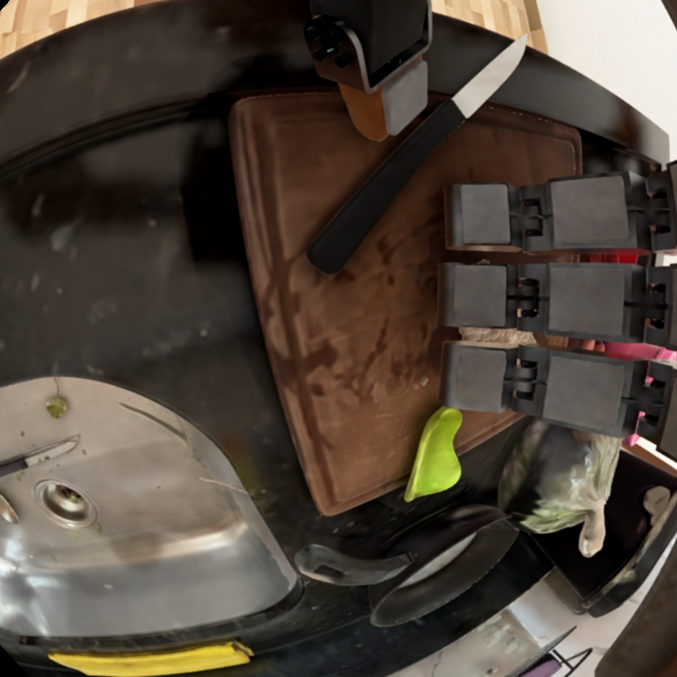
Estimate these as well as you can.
which is deeper the black handled knife at (x=397, y=174) or the small knife at (x=58, y=447) the small knife
Who's closer to the camera, the black frying pan at (x=456, y=536) or the green pepper at (x=435, y=476)? the green pepper
Give me the depth of the yellow cloth at (x=220, y=652). Spell it out. ten inches
What distance separates point (x=525, y=426) from the camera? Spell it out. twelve inches
